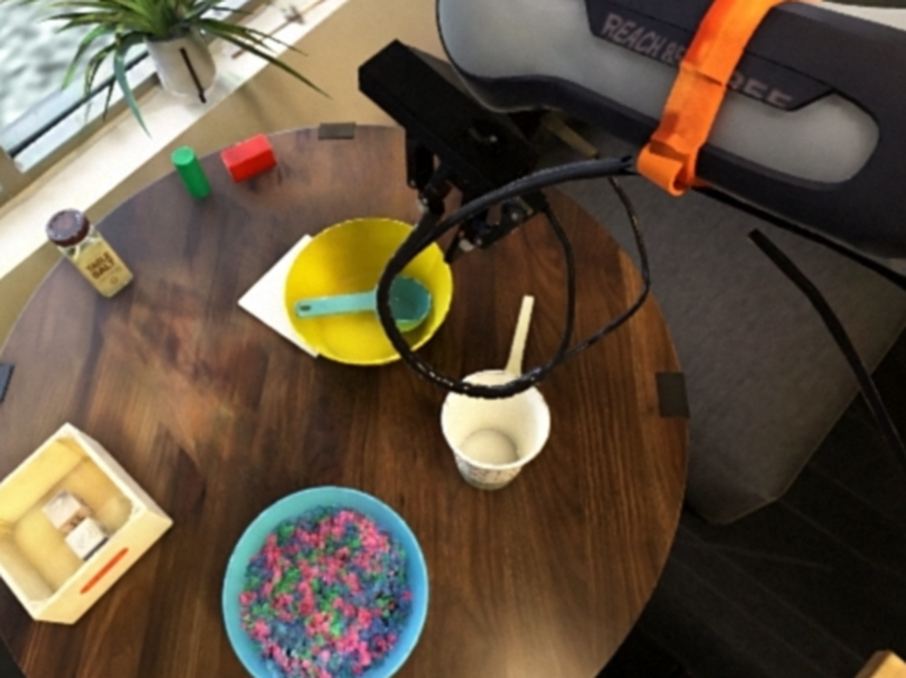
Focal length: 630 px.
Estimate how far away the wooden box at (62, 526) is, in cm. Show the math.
Real size ≈ 14.4 cm
Edge pixels: (12, 473), (114, 581)
Apparent size = √((114 − 12)² + (581 − 473)²) = 149 px
Distance from the camera = focal length × real size ÷ apparent size = 630 × 14.4 ÷ 149 = 60.9 cm
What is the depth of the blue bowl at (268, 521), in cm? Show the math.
Real size ≈ 17.6 cm
Edge pixels: (222, 594), (428, 594)
Apparent size = 428 − 222 = 206 px
Distance from the camera = focal length × real size ÷ apparent size = 630 × 17.6 ÷ 206 = 53.8 cm
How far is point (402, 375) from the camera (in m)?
0.679
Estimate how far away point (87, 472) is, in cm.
66.5
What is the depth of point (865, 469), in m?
1.576
